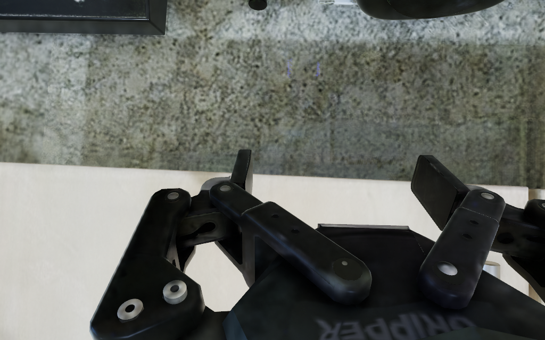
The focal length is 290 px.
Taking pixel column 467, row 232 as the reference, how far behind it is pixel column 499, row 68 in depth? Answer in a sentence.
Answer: The additional distance from the camera to pixel column 499, row 68, beyond pixel column 467, row 232, is 41.7 centimetres.
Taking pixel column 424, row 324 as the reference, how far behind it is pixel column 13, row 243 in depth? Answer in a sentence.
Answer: The additional distance from the camera to pixel column 13, row 243, beyond pixel column 424, row 324, is 16.0 centimetres.
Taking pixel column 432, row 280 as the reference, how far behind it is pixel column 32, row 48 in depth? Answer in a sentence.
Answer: The additional distance from the camera to pixel column 32, row 48, beyond pixel column 432, row 280, is 48.0 centimetres.
